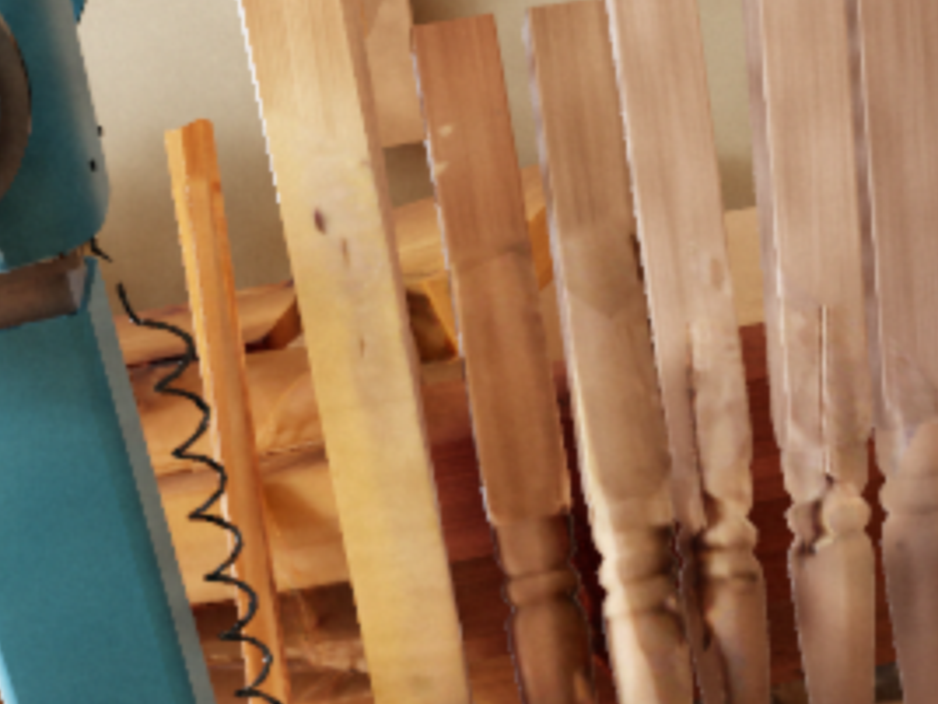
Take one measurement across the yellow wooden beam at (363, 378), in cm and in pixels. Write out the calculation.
True span ~ 10.3 cm
Opposite edges: (315, 387), (416, 370)
Span in pixels = sqrt((416 - 315)**2 + (387 - 370)**2) = 102 px
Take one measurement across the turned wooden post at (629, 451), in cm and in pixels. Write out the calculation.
True span ~ 9.1 cm
Opposite edges: (577, 458), (667, 446)
Span in pixels = sqrt((667 - 577)**2 + (458 - 446)**2) = 91 px
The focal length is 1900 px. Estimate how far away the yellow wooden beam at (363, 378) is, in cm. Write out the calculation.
Depth = focal length * true span / span in pixels = 1900 * 10.3 / 102 = 191.9 cm
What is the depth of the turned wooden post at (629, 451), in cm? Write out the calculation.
Depth = focal length * true span / span in pixels = 1900 * 9.1 / 91 = 190.0 cm
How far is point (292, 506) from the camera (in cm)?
204.1
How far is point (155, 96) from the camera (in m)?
2.732
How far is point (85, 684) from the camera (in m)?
1.421
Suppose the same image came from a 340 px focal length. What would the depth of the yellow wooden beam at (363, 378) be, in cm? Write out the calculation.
Depth = focal length * true span / span in pixels = 340 * 10.3 / 102 = 34.3 cm
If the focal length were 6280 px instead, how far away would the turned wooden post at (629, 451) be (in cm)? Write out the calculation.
Depth = focal length * true span / span in pixels = 6280 * 9.1 / 91 = 628.0 cm
